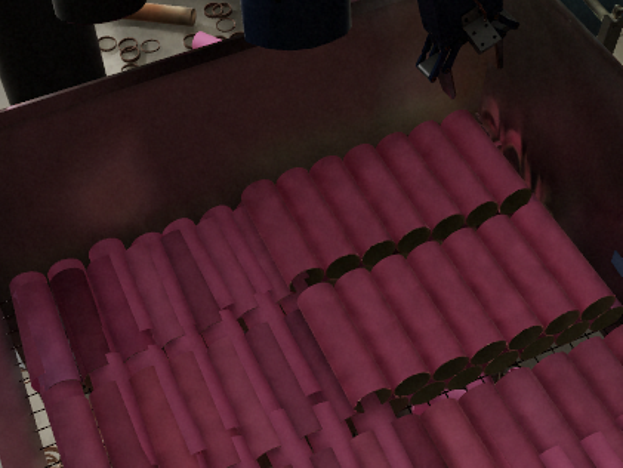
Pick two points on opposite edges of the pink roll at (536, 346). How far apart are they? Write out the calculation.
Real span ≈ 5.2 cm
Endpoints: (520, 358), (553, 335)
Span in the image = √((553 - 520)² + (358 - 335)²) = 40 px
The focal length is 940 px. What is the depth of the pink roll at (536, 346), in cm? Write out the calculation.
Depth = focal length × real span / span in the image = 940 × 5.2 / 40 = 122.2 cm
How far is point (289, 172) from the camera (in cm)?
134.7
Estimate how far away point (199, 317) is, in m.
1.26
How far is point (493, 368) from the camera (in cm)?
124.7
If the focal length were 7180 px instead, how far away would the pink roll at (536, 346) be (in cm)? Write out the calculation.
Depth = focal length × real span / span in the image = 7180 × 5.2 / 40 = 933.4 cm
